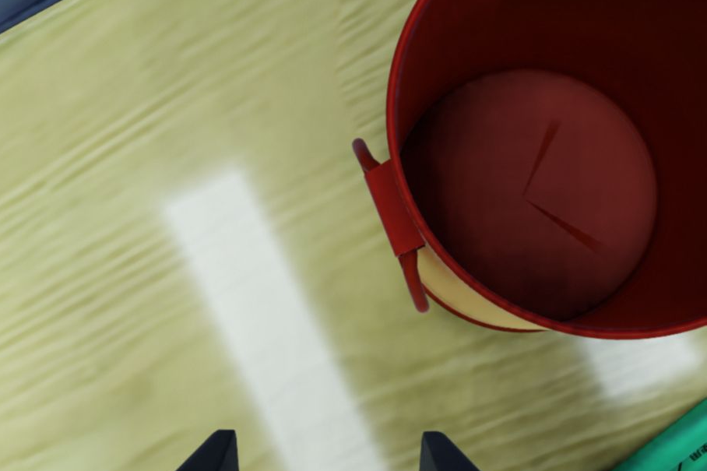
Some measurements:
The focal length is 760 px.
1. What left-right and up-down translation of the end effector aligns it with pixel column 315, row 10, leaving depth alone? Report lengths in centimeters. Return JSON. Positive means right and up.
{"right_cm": -0.6, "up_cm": 3.4}
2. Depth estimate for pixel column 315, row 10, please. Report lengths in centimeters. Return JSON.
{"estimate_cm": 28.2}
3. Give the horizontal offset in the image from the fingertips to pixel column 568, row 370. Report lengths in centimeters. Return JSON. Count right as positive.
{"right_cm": 8.5}
